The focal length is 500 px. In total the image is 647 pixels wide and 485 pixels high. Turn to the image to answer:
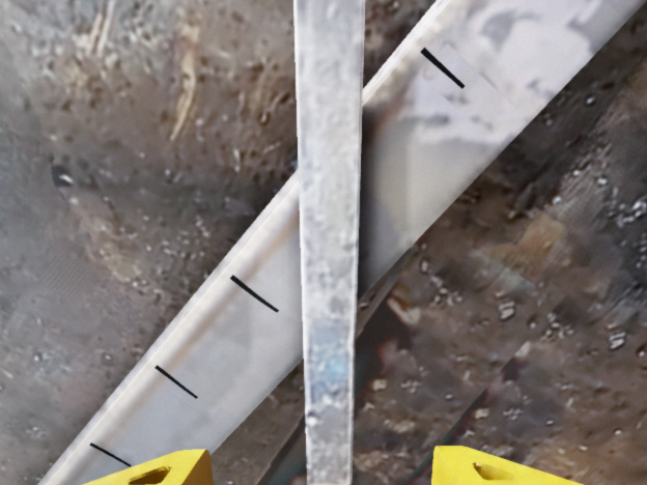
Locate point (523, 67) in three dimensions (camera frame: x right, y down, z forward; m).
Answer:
(0.065, -0.057, 0.163)

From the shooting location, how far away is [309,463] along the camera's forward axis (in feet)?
0.689

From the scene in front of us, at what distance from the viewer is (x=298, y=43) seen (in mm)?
154

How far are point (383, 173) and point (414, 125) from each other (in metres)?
0.019

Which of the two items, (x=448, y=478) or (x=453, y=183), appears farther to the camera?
(x=453, y=183)

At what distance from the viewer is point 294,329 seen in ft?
0.648

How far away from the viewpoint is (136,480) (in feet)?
0.261

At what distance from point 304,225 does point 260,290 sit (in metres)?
0.035

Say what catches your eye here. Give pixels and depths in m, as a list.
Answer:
- grey flat bar (331, 331): 0.188 m

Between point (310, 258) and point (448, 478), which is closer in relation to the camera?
point (448, 478)

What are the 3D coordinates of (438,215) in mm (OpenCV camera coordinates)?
(41, -10, 181)

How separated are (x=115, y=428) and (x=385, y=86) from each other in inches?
7.00

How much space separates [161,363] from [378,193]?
0.111 metres

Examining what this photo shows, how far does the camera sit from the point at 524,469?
0.079 m

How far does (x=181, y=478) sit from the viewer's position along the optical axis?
0.079 meters

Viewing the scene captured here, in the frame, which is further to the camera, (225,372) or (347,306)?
(225,372)

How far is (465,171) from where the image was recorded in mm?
175

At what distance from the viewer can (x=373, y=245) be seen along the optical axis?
0.185 m
